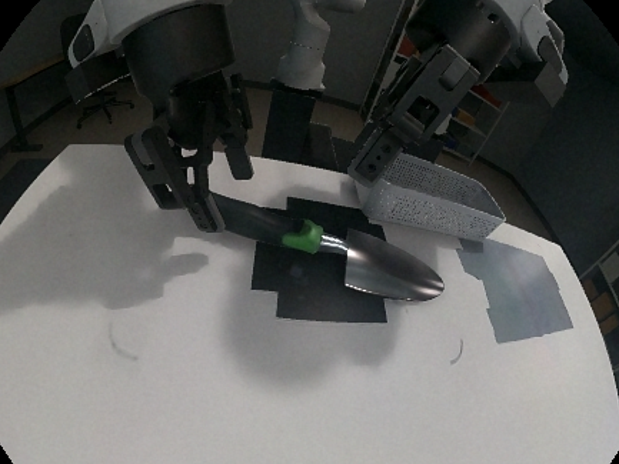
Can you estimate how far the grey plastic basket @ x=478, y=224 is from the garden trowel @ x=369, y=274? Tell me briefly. The distance from the garden trowel @ x=369, y=274 to the grey plastic basket @ x=478, y=224 is 0.216m.
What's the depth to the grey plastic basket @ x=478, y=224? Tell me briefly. The distance from the camera to the grey plastic basket @ x=478, y=224 is 0.315m.
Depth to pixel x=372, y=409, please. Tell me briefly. Relative to the camera, pixel x=372, y=409 sits at a depth of 0.158m.
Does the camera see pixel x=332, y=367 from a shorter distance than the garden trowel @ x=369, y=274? yes
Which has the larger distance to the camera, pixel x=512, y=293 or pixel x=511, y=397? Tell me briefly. For pixel x=512, y=293 versus pixel x=511, y=397, the deeper object is pixel x=512, y=293.
